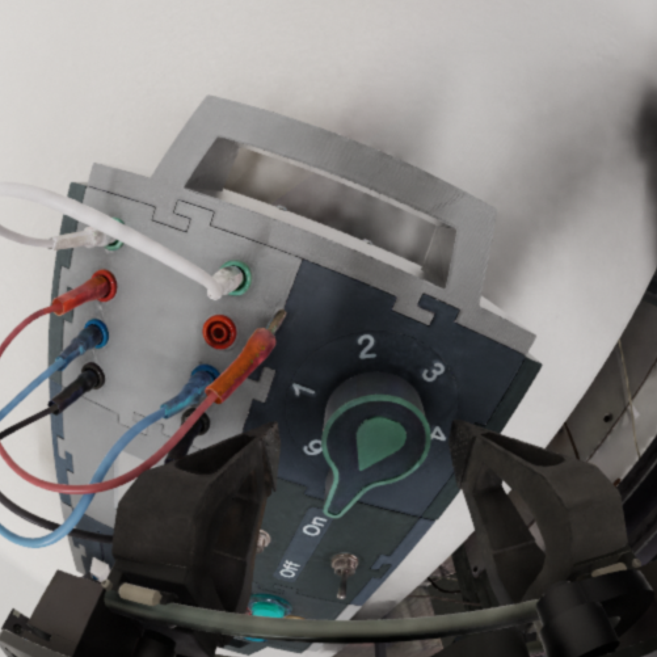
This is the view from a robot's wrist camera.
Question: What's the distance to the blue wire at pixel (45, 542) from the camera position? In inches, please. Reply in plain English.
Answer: It's 2.6 inches away.

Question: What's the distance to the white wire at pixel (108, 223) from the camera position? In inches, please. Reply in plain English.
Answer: It's 2.1 inches away.

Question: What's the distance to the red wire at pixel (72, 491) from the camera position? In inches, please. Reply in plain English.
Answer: It's 2.9 inches away.

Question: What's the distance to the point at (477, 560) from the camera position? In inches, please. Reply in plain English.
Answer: It's 16.7 inches away.

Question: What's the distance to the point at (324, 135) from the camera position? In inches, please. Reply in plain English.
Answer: It's 4.7 inches away.

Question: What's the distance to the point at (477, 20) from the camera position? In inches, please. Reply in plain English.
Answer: It's 6.5 inches away.

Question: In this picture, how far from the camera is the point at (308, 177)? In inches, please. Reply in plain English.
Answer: Maybe 8.1 inches.

